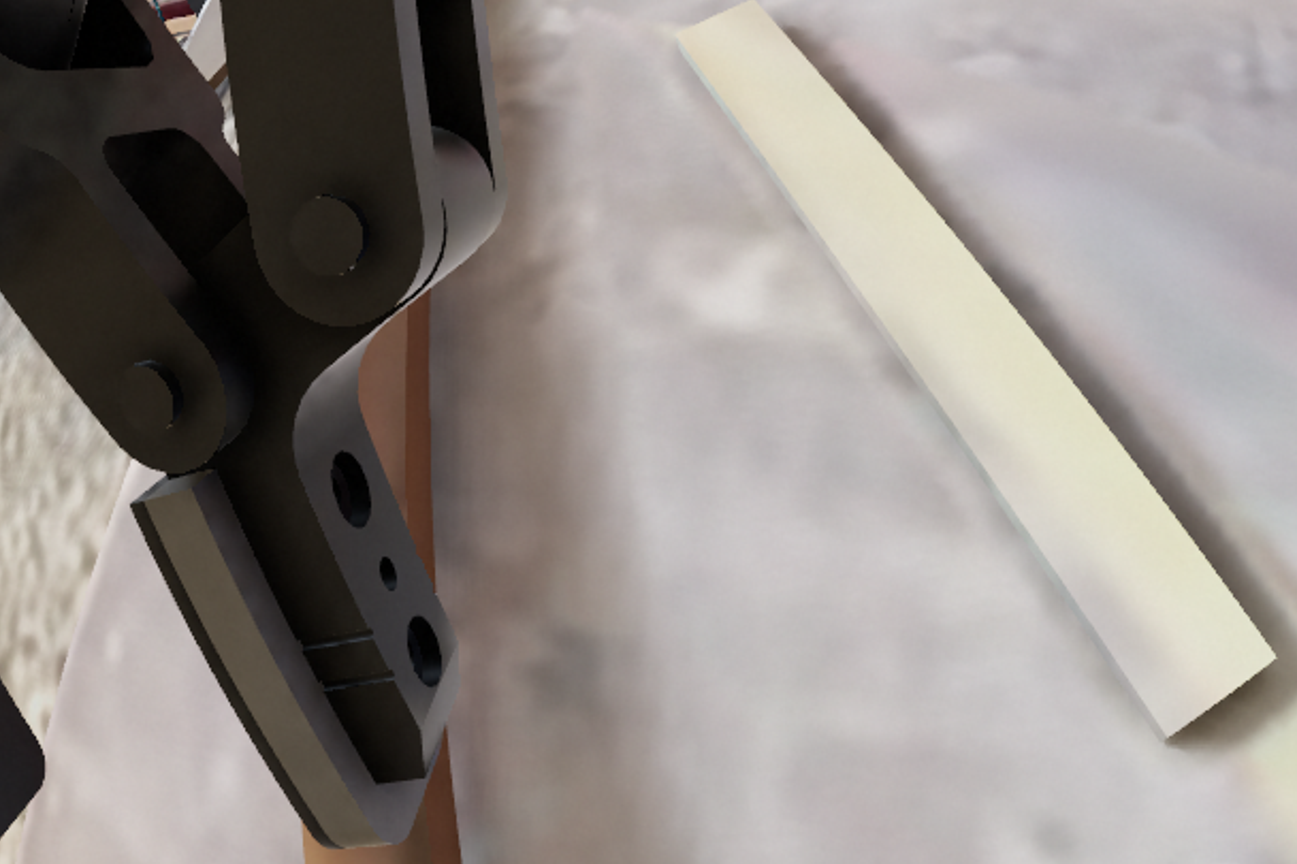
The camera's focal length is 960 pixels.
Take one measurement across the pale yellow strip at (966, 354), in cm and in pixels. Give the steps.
Actual size ~ 2.2 cm
Endpoints: (919, 387), (1021, 316)
Size in pixels = sqrt((1021 - 919)**2 + (387 - 316)**2) = 124 px
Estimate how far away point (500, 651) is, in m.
0.15
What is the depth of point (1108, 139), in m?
0.19
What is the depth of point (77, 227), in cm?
5.3
